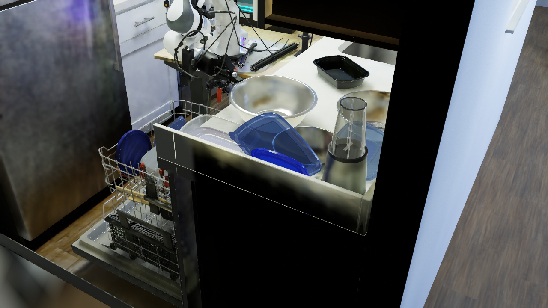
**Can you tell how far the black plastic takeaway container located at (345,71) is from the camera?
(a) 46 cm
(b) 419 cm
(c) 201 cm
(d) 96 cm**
c

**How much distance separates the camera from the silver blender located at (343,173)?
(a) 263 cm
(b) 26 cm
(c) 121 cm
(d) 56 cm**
c

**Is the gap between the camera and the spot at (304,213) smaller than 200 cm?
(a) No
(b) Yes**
b

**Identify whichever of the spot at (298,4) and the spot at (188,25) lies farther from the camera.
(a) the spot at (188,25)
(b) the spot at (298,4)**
a

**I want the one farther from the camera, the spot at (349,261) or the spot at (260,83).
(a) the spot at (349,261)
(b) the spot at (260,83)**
b

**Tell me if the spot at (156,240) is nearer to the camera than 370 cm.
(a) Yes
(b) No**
a

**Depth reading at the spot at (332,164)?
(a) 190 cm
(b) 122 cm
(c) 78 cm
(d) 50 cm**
b

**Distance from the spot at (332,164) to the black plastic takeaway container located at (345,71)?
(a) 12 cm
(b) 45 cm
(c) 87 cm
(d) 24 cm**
c

